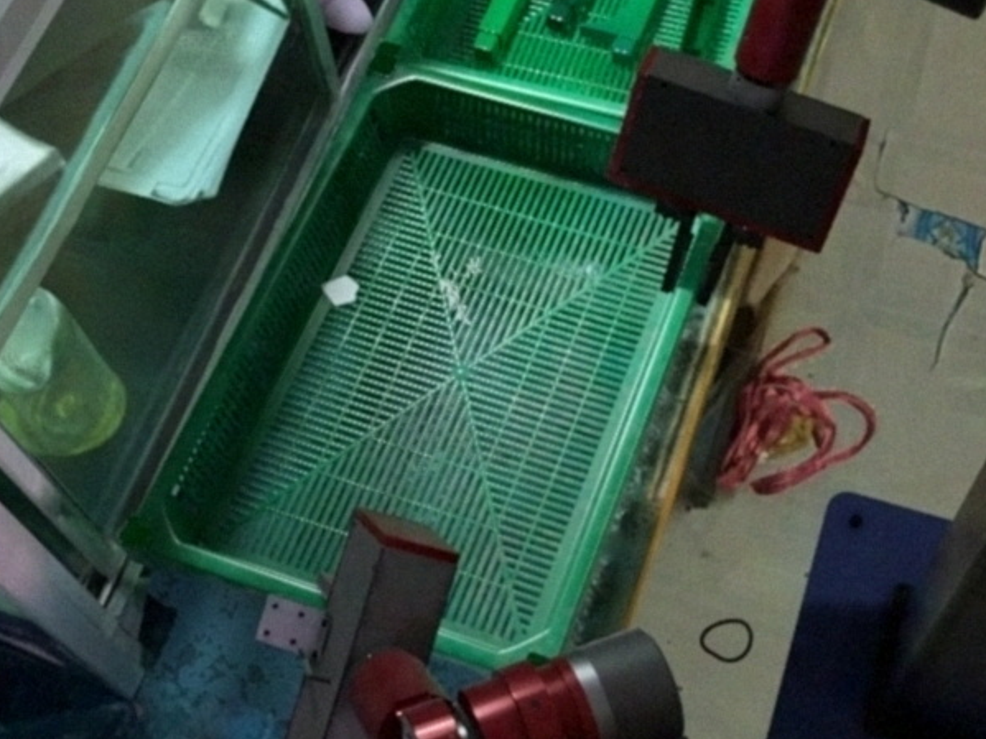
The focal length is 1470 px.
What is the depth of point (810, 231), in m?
0.953
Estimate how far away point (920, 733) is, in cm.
182.8
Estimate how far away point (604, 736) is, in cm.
65.2
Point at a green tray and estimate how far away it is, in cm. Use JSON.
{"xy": [619, 448], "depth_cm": 95.6}
